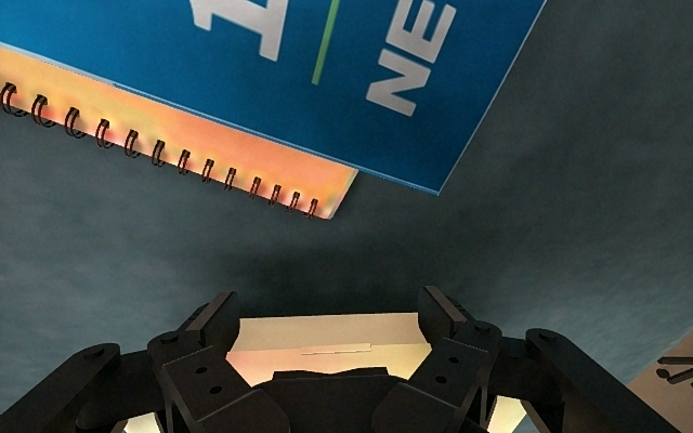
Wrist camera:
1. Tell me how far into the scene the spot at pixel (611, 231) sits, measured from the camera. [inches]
6.0
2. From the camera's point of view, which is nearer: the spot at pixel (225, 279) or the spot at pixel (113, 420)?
spot at pixel (113, 420)
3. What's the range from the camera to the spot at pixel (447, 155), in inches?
2.5
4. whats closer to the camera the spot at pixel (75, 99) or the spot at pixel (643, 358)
spot at pixel (75, 99)
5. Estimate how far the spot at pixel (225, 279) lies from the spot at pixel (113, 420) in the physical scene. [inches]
2.9
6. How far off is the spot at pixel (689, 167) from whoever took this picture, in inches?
5.2
